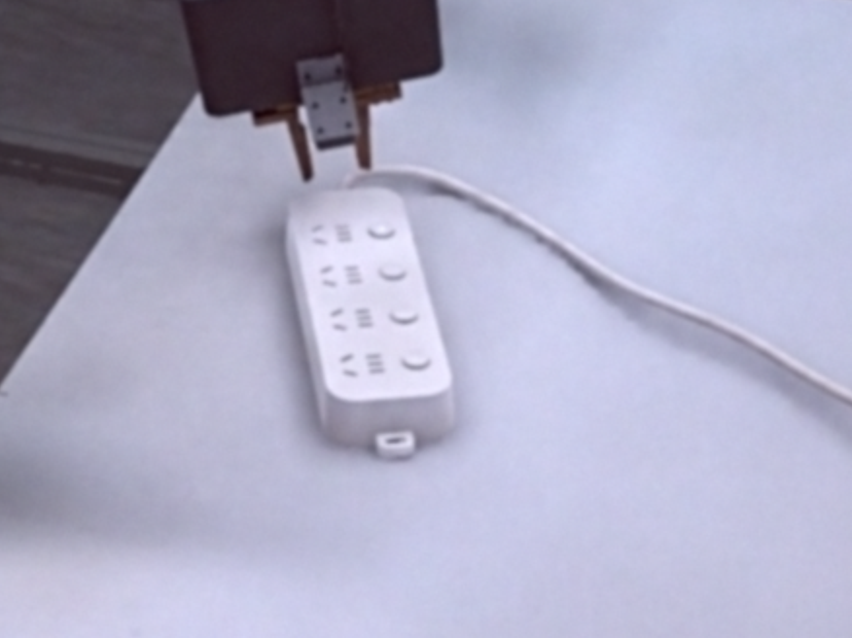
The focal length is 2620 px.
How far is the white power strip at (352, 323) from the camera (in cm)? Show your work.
Physical span ~ 7.2 cm
Endpoints: (303, 334), (431, 307)
Span in the image = sqrt((431 - 303)**2 + (334 - 307)**2) = 131 px
Depth = focal length * physical span / span in the image = 2620 * 7.2 / 131 = 144.0 cm
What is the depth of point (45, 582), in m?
1.299
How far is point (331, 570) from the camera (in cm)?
130.6
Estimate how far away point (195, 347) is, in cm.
146.3
